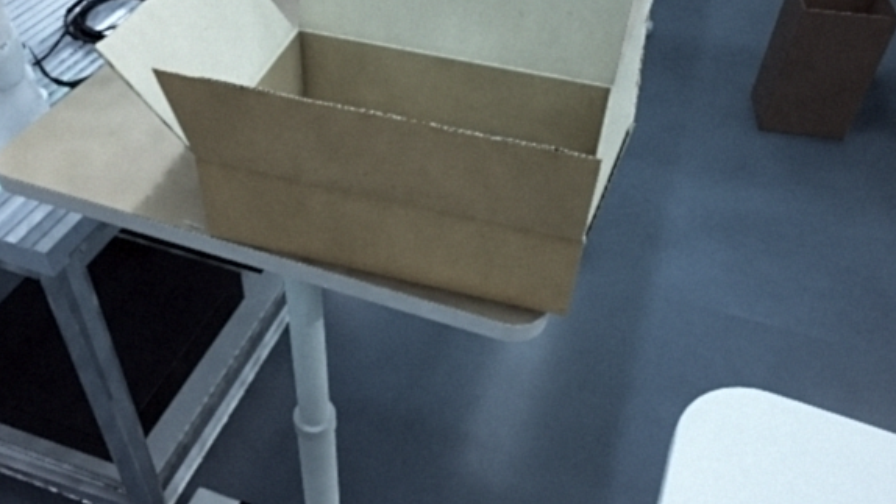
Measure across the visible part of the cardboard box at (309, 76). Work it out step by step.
True size ~ 45.3 cm
Opposite edges: (112, 32), (624, 148)
Apparent size = sqrt((624 - 112)**2 + (148 - 32)**2) = 525 px
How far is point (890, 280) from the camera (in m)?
2.108
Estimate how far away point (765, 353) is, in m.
1.907
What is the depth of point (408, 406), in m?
1.744
